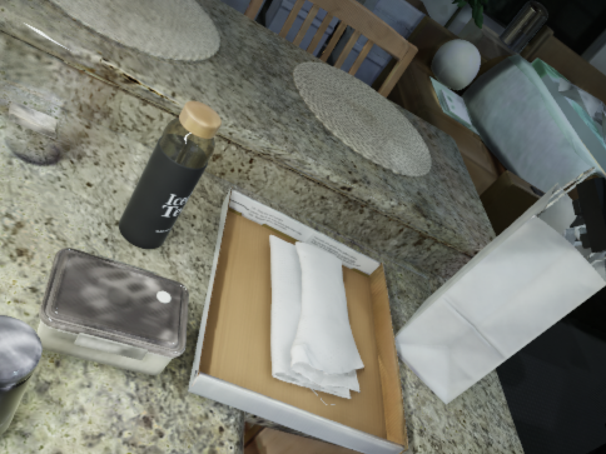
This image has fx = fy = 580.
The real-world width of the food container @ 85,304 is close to 16.3 cm.
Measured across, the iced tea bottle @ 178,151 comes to 6.8 cm.
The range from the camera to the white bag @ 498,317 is 90.8 cm.
